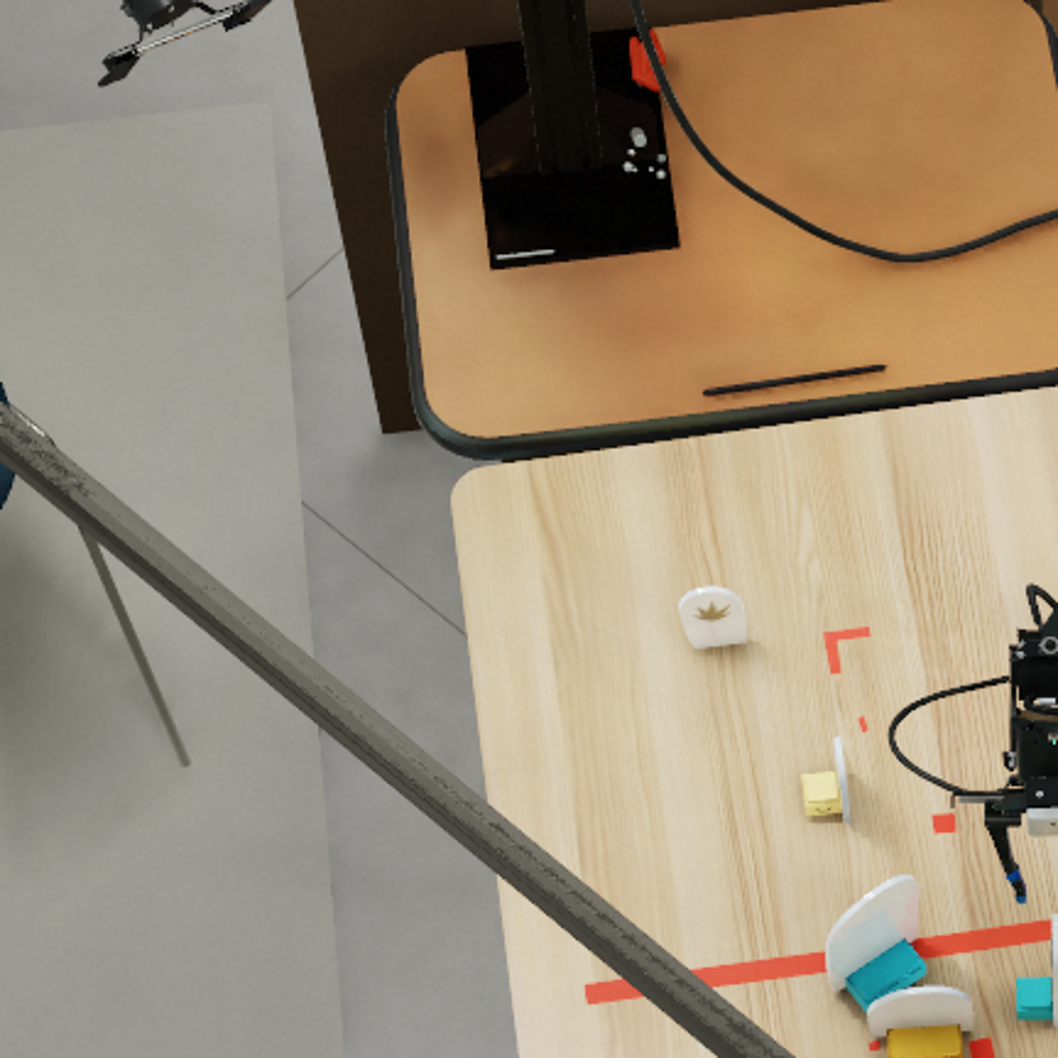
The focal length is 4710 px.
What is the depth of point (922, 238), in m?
4.445
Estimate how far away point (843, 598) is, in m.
4.266
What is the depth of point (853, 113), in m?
4.514
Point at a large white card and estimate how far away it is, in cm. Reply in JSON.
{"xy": [880, 917], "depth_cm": 400.1}
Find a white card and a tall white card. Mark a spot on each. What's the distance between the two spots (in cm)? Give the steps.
White card: pixel (912, 1024), depth ~ 403.3 cm
Tall white card: pixel (1042, 993), depth ~ 404.8 cm
Gap in the image plane ~ 11.4 cm
Depth gap = 404.8 - 403.3 = 1.5 cm
Total distance = sqrt(gap in the image plane**2 + depth gap**2) = sqrt(11.4**2 + 1.5**2) = 11.5 cm
